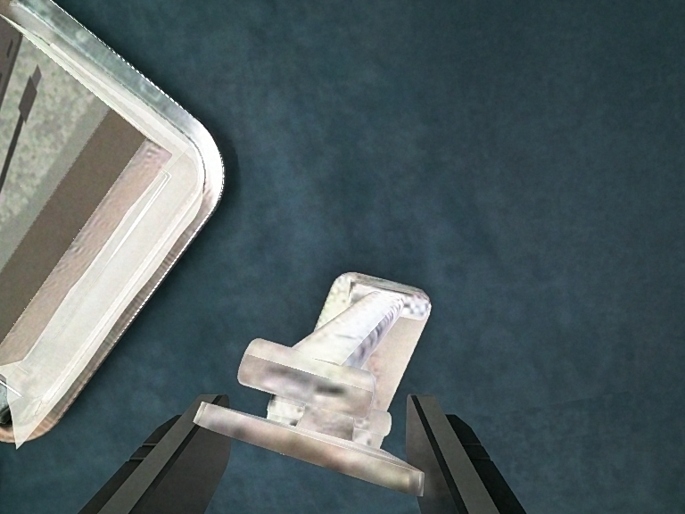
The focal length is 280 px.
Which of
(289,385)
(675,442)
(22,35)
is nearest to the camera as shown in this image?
(289,385)

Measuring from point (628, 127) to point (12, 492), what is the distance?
0.503 metres

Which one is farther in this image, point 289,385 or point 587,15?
point 587,15

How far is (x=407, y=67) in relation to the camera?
0.176 metres

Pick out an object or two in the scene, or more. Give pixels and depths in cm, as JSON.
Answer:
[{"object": "white phone stand", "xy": [367, 339], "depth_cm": 9.4}, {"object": "white sheet", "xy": [55, 354], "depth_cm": 17.8}]

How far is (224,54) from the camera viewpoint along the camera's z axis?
0.579 ft

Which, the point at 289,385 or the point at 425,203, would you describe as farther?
the point at 425,203

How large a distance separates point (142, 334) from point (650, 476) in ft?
1.250

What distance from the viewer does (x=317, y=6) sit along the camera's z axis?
0.567 feet

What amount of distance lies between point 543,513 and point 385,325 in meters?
0.235

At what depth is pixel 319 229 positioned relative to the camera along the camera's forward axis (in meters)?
0.189

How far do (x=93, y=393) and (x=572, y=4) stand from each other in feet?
1.332

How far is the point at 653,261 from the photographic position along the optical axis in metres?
0.189

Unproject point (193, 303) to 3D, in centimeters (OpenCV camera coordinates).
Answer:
(-10.2, 3.2, 19.6)

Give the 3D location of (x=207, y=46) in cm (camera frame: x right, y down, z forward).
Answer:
(-8.4, -13.0, 17.6)

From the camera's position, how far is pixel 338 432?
0.562 ft

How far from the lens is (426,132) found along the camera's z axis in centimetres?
18.1

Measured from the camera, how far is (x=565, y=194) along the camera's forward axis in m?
0.185
